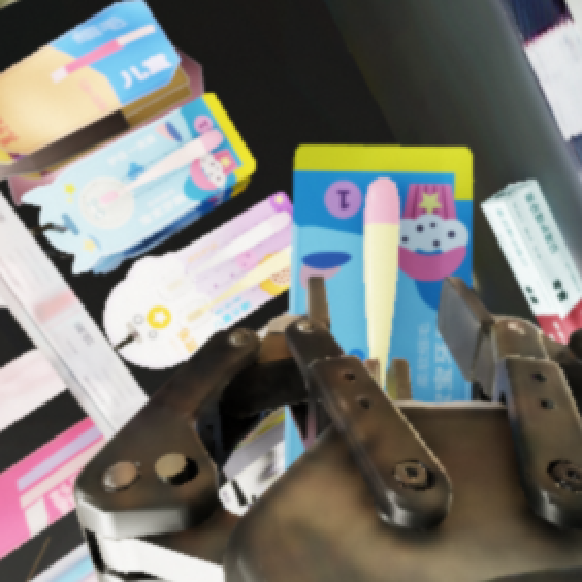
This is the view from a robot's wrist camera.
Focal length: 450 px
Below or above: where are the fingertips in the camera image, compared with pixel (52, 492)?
above

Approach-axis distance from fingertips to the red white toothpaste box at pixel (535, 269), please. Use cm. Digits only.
31.3

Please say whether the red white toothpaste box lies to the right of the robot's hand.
yes

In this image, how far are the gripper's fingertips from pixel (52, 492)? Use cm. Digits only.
43.4

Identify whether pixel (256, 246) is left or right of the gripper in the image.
left

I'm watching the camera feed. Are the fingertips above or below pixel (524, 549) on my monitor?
above

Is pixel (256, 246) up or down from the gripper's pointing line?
down

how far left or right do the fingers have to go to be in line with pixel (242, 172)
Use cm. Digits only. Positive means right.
-8.9

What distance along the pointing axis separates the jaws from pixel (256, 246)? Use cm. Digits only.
26.5

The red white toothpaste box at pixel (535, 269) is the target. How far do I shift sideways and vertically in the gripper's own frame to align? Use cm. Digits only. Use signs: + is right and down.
23.1, 11.5

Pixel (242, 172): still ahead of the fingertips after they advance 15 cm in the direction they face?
yes

